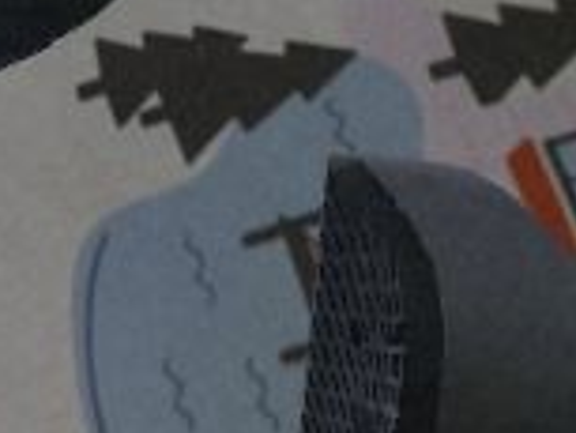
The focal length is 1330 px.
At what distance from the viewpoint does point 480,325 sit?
0.089m

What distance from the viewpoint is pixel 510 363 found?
3.46 inches

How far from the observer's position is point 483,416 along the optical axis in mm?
87

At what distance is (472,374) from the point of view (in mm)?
87
